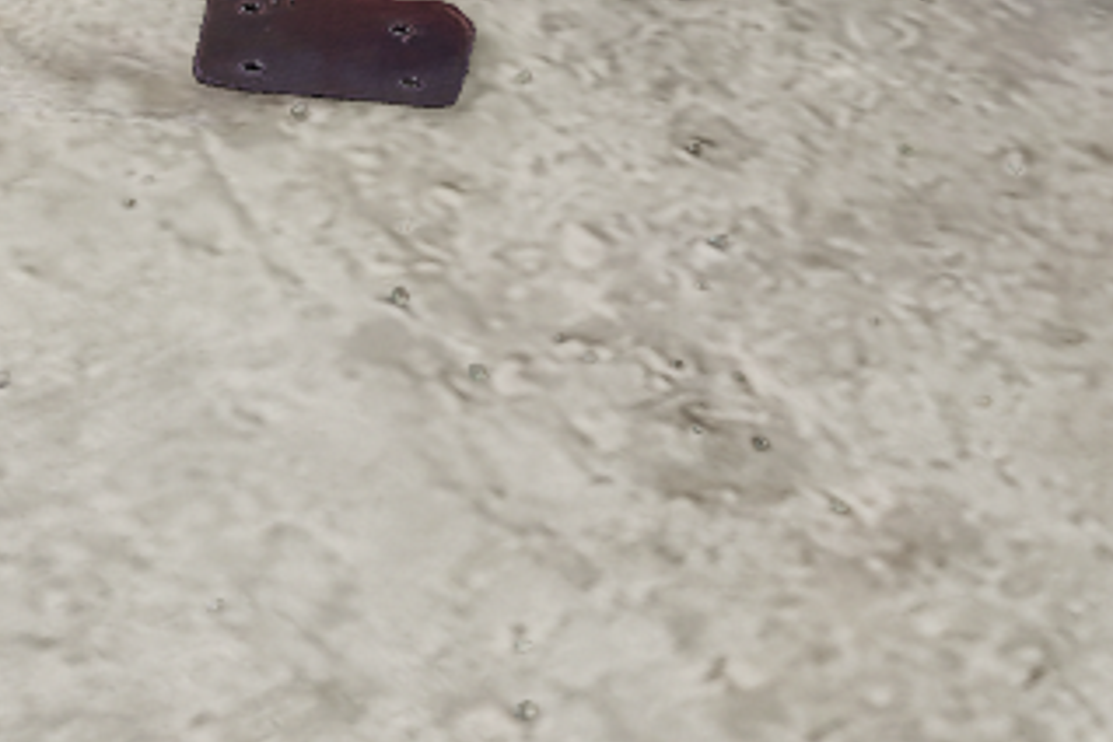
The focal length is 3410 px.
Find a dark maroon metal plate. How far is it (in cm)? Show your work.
Pixel: (435, 47)
Opposite edges: (200, 31), (468, 57)
Apparent size = sqrt((468 - 200)^2 + (57 - 31)^2) = 269 px
Actual size ≈ 20.4 cm
Depth = focal length * actual size / apparent size = 3410 * 20.4 / 269 = 258.6 cm
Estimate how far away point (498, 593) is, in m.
2.111
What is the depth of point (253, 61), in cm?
256.0
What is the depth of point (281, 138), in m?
2.497
